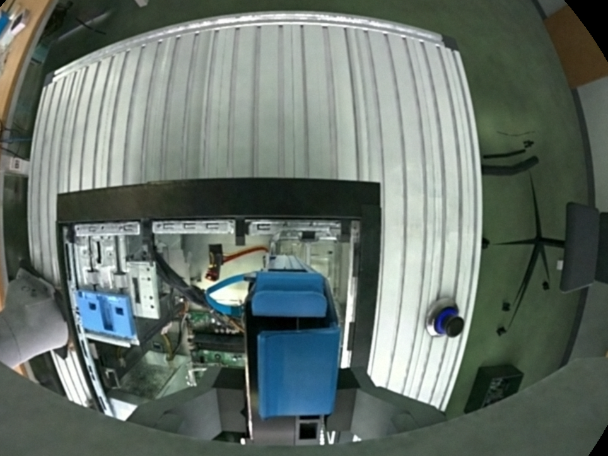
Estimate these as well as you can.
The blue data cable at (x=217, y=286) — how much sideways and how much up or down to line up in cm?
Roughly 7.2 cm left and 0.4 cm up.

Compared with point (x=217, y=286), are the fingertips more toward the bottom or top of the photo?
The fingertips are nearer the bottom of the photo than point (x=217, y=286).

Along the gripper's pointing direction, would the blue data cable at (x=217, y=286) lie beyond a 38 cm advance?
no

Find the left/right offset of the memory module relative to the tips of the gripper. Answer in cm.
Probably 10.5 cm left.

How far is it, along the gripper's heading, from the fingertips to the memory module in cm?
The memory module: 28.7 cm.

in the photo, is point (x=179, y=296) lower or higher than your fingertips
In the photo, point (x=179, y=296) appears higher than the fingertips.

